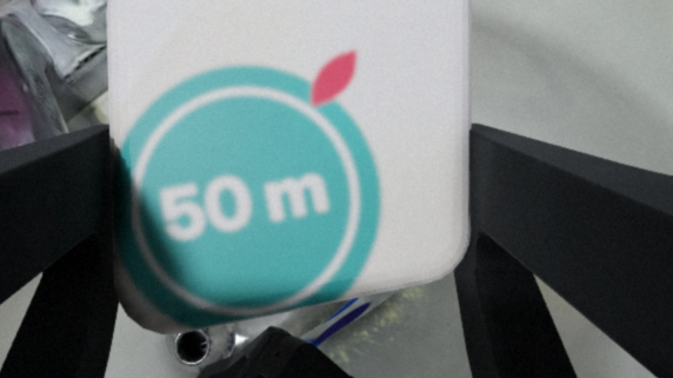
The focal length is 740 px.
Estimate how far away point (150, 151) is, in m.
0.078
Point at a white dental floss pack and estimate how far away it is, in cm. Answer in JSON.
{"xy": [288, 51], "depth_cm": 8.0}
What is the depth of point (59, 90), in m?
0.316
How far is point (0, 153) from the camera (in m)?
0.064
